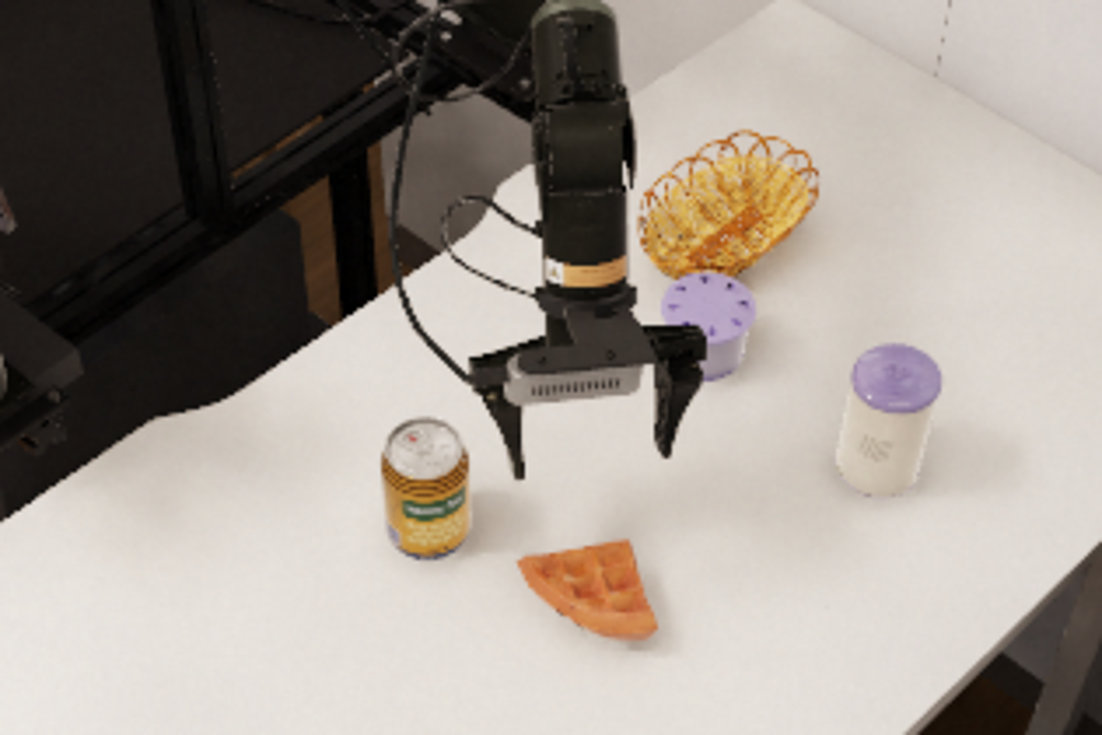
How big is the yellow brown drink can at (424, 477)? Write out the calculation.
Real size ≈ 10.7 cm
Edges: (421, 416), (430, 559)
Size in the image = √((430 - 421)² + (559 - 416)²) = 143 px
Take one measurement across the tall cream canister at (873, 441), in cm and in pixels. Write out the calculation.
Real size ≈ 6.3 cm
Edges: (839, 435), (922, 452)
Size in the image = √((922 - 839)² + (452 - 435)²) = 85 px
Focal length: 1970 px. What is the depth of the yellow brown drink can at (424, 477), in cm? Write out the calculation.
Depth = focal length · real size / size in the image = 1970 · 10.7 / 143 = 147.4 cm
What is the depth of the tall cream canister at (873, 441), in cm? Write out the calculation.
Depth = focal length · real size / size in the image = 1970 · 6.3 / 85 = 146.0 cm
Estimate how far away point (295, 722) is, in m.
1.379
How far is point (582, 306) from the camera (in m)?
1.290
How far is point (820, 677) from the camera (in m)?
1.410
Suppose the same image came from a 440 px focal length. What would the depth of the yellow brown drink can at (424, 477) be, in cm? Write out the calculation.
Depth = focal length · real size / size in the image = 440 · 10.7 / 143 = 32.9 cm
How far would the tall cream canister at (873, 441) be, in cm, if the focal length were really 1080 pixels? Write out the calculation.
Depth = focal length · real size / size in the image = 1080 · 6.3 / 85 = 80.0 cm
